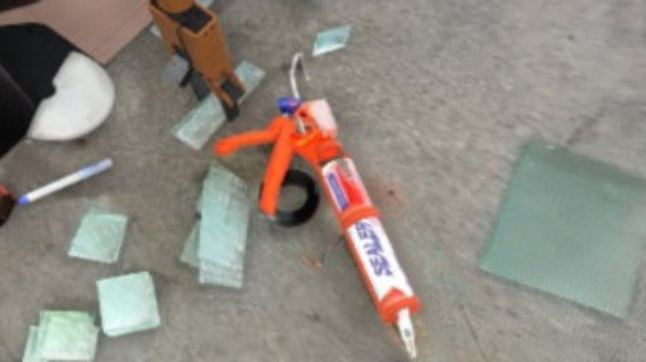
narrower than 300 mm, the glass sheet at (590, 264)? Yes.
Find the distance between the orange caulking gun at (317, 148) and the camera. 938 mm.
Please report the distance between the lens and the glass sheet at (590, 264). 928 mm.
